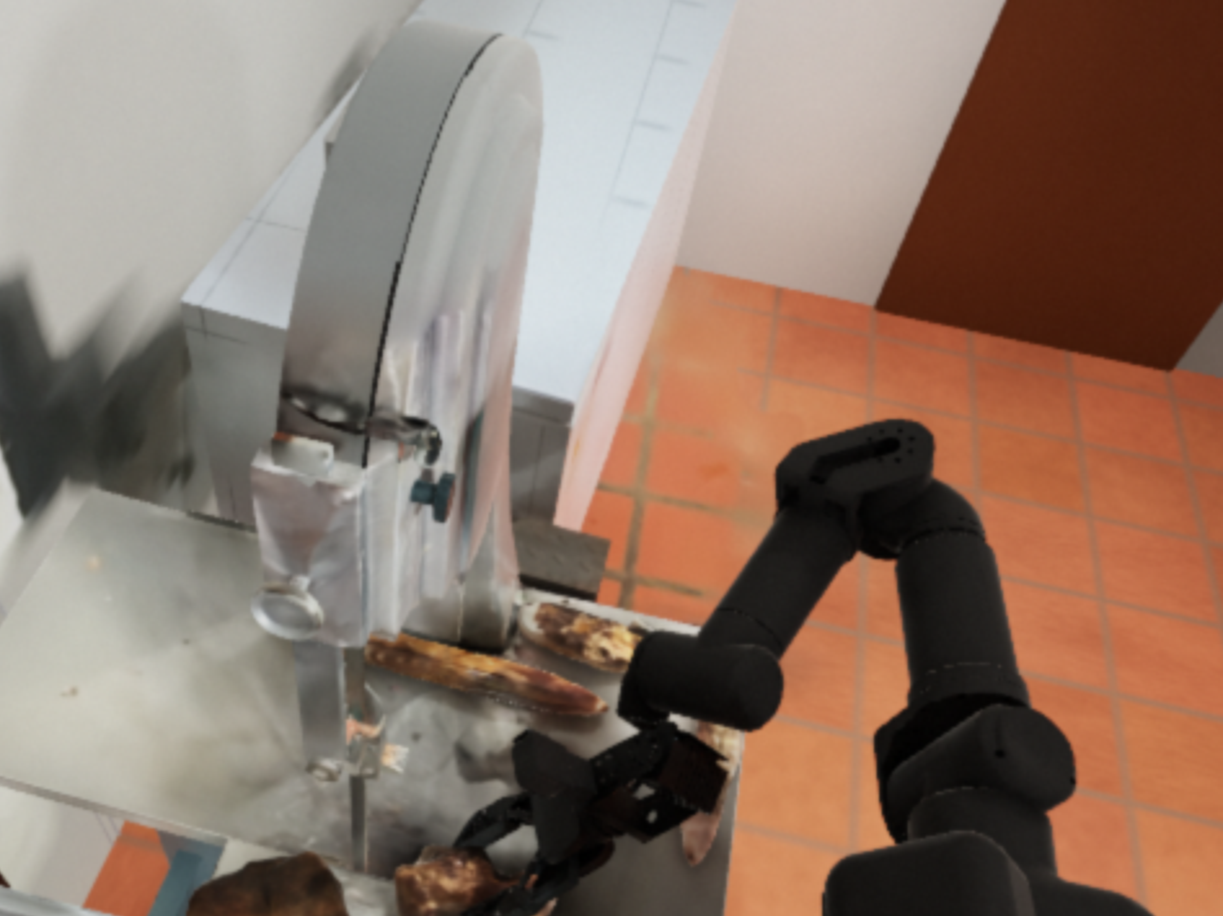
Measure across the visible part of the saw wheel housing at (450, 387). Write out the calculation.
True size ≈ 35.6 cm
Opposite edges: (439, 600), (468, 69)
Apparent size = √((468 - 439)² + (600 - 69)²) = 532 px
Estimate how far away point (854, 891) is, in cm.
66.3
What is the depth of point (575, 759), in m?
0.93
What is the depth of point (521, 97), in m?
0.71
